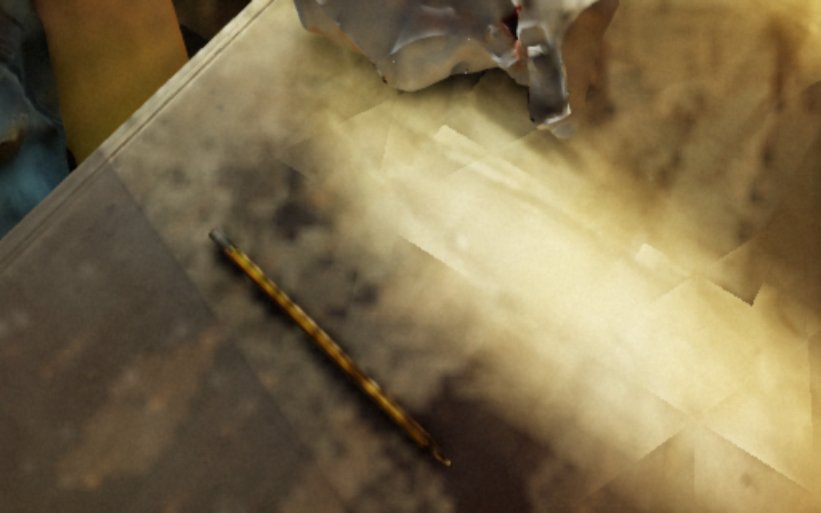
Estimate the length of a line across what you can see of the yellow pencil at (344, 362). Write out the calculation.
Physical size ≈ 17.5 cm
Endpoints: (210, 230), (450, 466)
Apparent size = √((450 - 210)² + (466 - 230)²) = 337 px
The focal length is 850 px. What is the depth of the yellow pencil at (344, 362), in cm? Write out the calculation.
Depth = focal length · physical size / apparent size = 850 · 17.5 / 337 = 44.1 cm
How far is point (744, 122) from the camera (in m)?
0.529
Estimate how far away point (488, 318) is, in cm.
45.1
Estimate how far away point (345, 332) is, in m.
0.439
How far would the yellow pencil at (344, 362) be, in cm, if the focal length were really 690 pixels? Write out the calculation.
Depth = focal length · physical size / apparent size = 690 · 17.5 / 337 = 35.8 cm
